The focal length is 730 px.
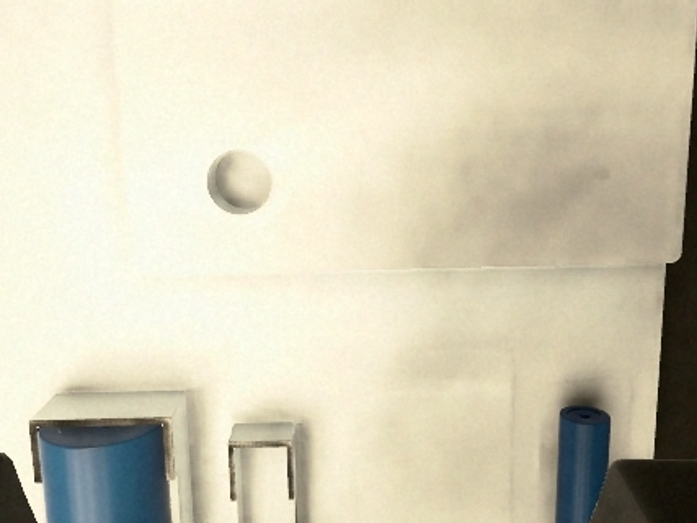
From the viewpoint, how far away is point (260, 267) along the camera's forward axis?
0.650 ft

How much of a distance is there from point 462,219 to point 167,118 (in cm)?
8.3

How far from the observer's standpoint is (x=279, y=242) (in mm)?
197

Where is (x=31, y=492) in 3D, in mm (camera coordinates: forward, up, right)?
(223, -71, -97)

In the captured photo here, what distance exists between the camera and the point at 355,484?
8.89 inches

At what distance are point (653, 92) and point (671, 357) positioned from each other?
0.084 meters

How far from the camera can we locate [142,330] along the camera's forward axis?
215 millimetres

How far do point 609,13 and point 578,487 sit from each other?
0.430ft

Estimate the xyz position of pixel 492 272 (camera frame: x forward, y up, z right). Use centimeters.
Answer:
(21.5, -0.3, 4.2)

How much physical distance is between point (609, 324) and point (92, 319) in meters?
0.153

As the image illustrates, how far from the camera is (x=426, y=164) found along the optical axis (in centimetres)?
19.4

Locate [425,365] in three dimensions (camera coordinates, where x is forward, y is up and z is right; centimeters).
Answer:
(21.9, -3.1, 2.3)

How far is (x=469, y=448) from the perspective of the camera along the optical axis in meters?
0.225

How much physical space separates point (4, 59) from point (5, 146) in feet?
0.077

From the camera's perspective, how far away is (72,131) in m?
0.203

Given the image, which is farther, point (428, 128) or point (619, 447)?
point (619, 447)

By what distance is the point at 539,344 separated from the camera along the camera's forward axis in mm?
219

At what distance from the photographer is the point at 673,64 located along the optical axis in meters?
0.192

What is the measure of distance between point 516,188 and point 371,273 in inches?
1.88

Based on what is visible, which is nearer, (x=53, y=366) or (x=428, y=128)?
(x=428, y=128)
